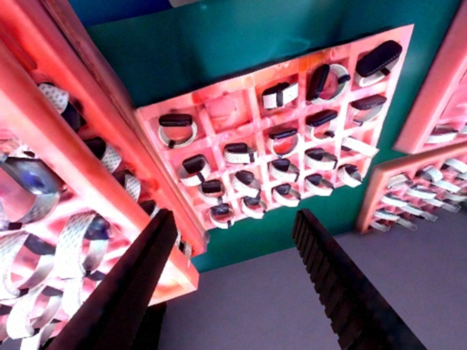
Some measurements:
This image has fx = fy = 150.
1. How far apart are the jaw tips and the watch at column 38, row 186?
Around 7.8 in
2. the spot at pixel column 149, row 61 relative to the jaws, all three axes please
Left by 5.3 in / up by 5.0 in / forward by 8.2 in
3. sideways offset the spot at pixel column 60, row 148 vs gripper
Left by 5.9 in
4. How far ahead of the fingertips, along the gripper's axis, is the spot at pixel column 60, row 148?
Around 1.7 in
